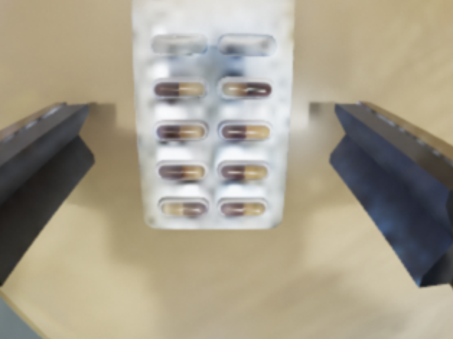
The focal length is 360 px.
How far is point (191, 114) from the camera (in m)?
0.14
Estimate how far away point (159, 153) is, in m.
0.14
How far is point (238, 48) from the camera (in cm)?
12.6
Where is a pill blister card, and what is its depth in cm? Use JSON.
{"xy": [234, 133], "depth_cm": 13.5}
